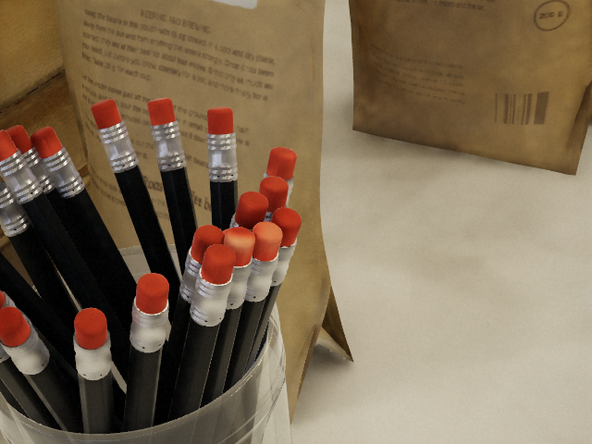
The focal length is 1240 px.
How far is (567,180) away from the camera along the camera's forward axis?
0.601 meters

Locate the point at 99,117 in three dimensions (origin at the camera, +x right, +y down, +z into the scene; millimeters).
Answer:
(-54, -29, 338)

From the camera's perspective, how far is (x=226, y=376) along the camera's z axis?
1.007ft

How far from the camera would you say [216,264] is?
270mm

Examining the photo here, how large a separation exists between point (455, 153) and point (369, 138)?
0.048m

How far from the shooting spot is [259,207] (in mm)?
284

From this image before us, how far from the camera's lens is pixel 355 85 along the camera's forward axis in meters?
0.656

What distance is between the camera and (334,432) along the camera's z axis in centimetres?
48.0

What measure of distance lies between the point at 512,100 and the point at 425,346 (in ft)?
0.495

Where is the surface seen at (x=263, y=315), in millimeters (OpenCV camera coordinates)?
(-8, 23, 301)

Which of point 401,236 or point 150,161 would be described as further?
point 401,236

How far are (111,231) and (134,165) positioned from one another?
157mm

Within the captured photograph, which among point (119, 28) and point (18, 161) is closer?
point (18, 161)

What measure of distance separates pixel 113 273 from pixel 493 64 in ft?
0.978

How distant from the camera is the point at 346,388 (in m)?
0.499

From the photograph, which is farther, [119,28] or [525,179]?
[525,179]

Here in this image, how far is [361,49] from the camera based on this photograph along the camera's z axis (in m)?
0.649
